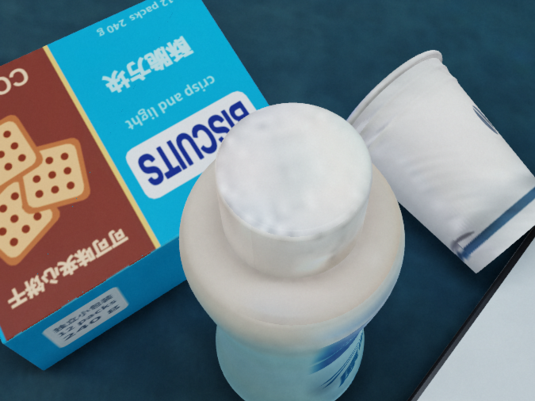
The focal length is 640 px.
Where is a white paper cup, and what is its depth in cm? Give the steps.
Position in the image: (442, 134)
Endpoints: (382, 80), (510, 245)
Apparent span = sqrt((510 - 382)^2 + (245 - 80)^2) = 209 px
True span ≈ 9.7 cm
Distance = focal length * true span / apparent span = 640 * 9.7 / 209 = 29.7 cm
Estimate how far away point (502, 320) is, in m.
0.317
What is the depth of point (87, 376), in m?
0.304
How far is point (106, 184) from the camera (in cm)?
29.2
